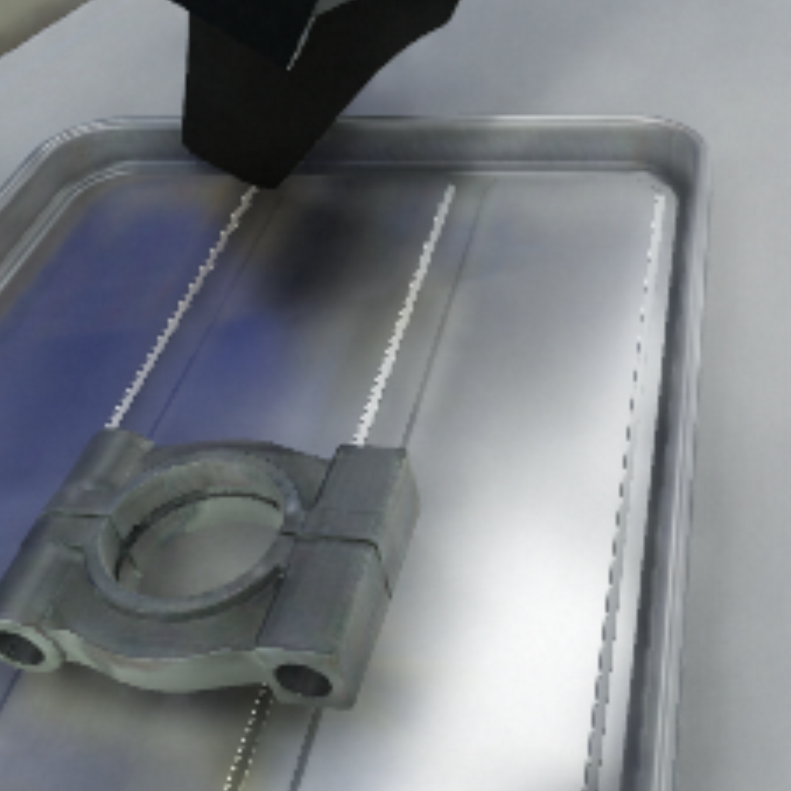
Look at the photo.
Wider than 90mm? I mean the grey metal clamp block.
No
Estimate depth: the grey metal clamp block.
Somewhere near 153mm.
